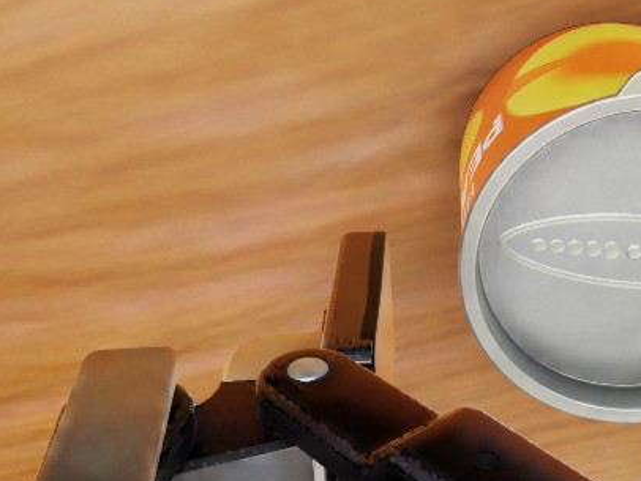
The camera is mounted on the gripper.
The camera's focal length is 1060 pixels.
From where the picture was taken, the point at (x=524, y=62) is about 22 cm away.
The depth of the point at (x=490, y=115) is 21 cm.
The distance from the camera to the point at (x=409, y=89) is 24 cm.
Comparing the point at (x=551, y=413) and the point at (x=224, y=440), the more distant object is the point at (x=551, y=413).
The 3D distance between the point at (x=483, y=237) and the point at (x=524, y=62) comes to 5 cm.
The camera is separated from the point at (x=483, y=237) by 20 cm.
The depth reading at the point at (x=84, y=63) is 24 cm.
